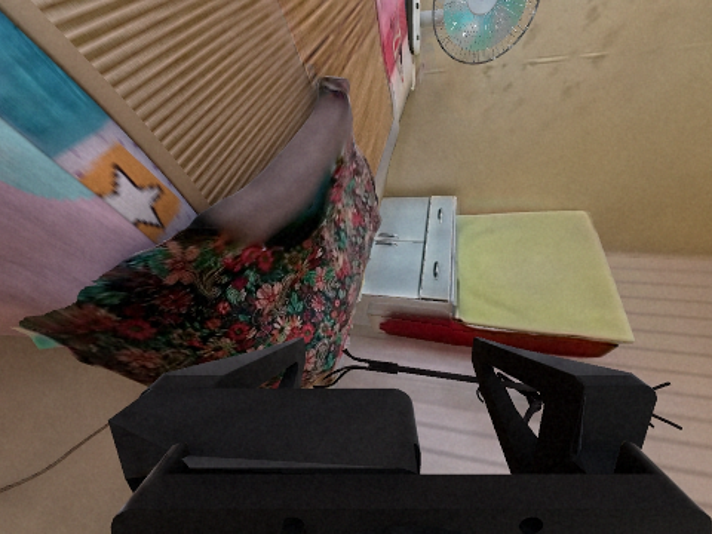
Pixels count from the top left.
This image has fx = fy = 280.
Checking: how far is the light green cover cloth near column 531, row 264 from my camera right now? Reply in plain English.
Relative to the camera, the light green cover cloth near column 531, row 264 sits at a depth of 1508 mm.
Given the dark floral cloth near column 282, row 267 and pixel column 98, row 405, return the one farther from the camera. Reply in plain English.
Of the dark floral cloth near column 282, row 267 and pixel column 98, row 405, the one with the larger depth is pixel column 98, row 405.
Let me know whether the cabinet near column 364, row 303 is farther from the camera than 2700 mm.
nope
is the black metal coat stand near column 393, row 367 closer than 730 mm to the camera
nope
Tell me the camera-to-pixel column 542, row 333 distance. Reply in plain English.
The estimated depth of pixel column 542, row 333 from the camera is 1301 mm.
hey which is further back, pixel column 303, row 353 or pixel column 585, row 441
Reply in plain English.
Of pixel column 303, row 353 and pixel column 585, row 441, the more remote from the camera is pixel column 303, row 353.
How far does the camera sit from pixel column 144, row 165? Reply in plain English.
The camera sees pixel column 144, row 165 at a depth of 210 mm.
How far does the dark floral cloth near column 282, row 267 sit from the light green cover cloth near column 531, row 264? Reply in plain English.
The straight-line distance between the light green cover cloth near column 531, row 264 and the dark floral cloth near column 282, row 267 is 1617 mm.
